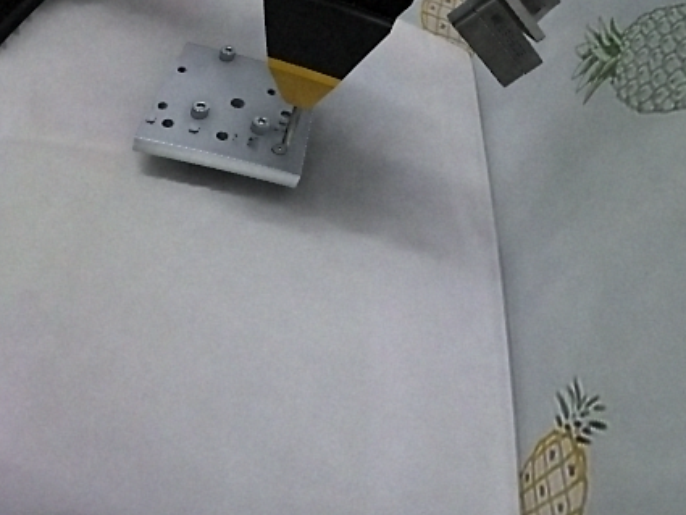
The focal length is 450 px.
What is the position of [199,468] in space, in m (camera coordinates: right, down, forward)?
(-0.086, 0.115, 0.231)

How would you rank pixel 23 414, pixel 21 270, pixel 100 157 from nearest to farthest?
pixel 23 414 < pixel 21 270 < pixel 100 157

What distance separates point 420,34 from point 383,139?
0.251 metres

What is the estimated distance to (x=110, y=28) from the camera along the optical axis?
1.237 ft

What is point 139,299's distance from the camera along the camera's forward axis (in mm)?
269

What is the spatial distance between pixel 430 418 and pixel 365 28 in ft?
0.810

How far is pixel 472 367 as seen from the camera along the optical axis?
1.089 feet

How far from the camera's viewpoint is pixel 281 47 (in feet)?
0.628

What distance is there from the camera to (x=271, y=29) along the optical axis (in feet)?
0.611

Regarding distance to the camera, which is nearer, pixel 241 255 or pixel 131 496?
pixel 131 496

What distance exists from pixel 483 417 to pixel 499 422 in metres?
0.016

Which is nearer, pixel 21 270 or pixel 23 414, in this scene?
pixel 23 414

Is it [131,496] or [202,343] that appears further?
[202,343]

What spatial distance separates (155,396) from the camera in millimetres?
243

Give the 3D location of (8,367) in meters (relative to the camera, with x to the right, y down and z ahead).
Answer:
(-0.203, 0.053, 0.217)

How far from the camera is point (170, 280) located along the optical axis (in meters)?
0.283

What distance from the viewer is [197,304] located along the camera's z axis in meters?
0.282

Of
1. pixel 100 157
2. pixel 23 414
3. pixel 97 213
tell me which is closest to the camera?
pixel 23 414

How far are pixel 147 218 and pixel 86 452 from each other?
0.512 feet

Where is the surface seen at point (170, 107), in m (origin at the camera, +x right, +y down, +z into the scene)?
(-0.125, -0.109, 0.301)

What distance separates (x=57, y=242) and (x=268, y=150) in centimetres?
15.7

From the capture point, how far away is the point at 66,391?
0.225m

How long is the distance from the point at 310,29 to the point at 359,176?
20.8cm
